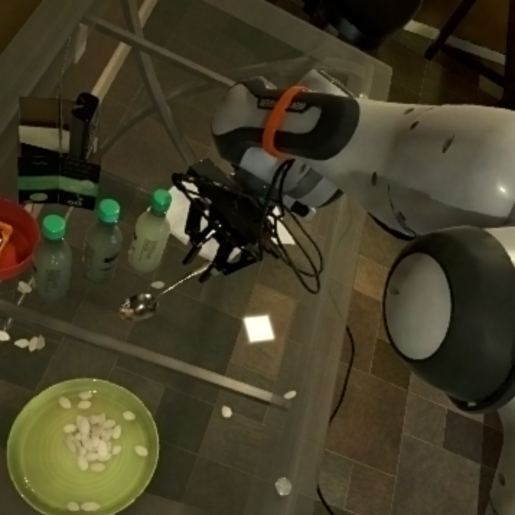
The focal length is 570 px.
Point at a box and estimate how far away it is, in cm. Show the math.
Pixel: (54, 170)
Edges: (59, 70), (59, 204)
Size in the image = 204 - 70 = 134 px
Actual size: about 19.3 cm
Distance = focal length * actual size / size in the image = 570 * 19.3 / 134 = 82.1 cm
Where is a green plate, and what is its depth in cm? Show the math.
Pixel: (31, 472)
Edges: (7, 450), (158, 450)
Size in the image = 158 - 7 = 151 px
Actual size: about 18.6 cm
Distance = focal length * actual size / size in the image = 570 * 18.6 / 151 = 70.2 cm
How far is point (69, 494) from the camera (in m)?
0.719
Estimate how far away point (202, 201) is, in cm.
86.3
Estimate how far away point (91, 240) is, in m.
0.767
